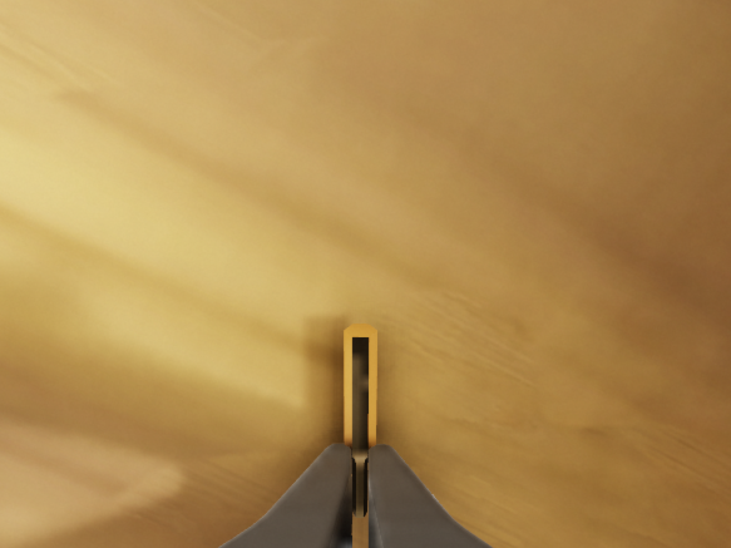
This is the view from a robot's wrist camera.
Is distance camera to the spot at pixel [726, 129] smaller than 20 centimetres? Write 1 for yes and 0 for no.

1

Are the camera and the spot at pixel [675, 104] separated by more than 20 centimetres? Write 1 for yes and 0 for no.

0

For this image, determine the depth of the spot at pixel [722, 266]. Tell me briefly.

Roughly 11.1 centimetres from the viewpoint.

